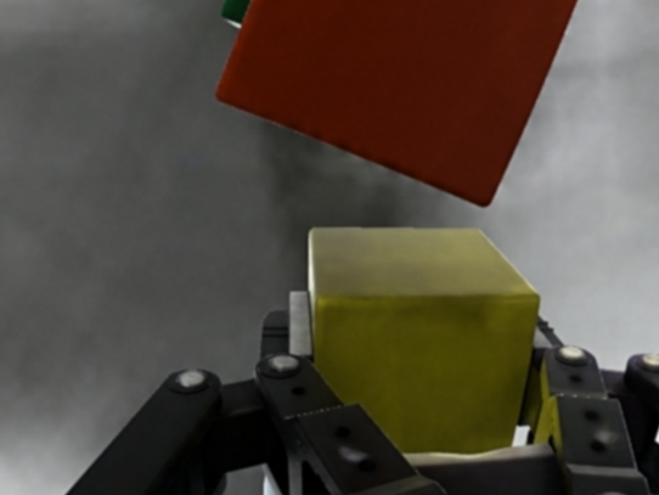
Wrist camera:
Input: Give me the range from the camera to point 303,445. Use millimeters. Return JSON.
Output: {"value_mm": 92}
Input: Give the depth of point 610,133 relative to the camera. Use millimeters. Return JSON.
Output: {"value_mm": 200}
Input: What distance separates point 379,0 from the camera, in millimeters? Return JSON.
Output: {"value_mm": 87}
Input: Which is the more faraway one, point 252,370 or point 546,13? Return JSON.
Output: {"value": "point 252,370"}
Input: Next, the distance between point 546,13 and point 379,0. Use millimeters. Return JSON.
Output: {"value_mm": 28}
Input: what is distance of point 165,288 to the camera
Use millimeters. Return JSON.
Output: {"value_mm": 204}
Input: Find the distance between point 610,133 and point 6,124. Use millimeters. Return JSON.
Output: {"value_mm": 214}
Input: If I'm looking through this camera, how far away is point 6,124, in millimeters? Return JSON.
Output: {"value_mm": 181}
